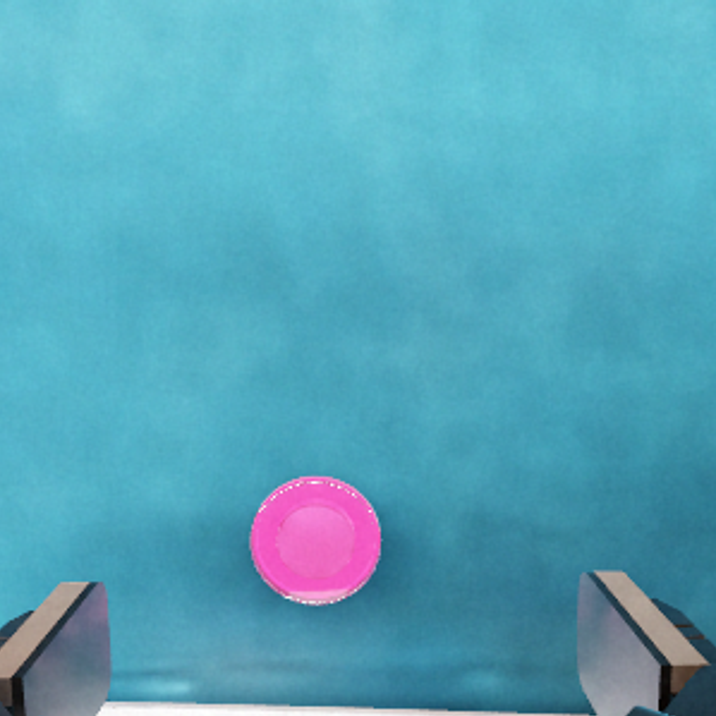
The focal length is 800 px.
fingertip plane to the pink disc @ 305,516: 3.0 centimetres
fingertips to the point at 154,587: 6.0 centimetres
forward gap from the gripper tips along the gripper's pointing direction to the point at 288,451: 3.7 centimetres
the pink disc @ 305,516 lateral displacement from the fingertips: left 0.9 centimetres
required lateral move for the point at 207,523: left
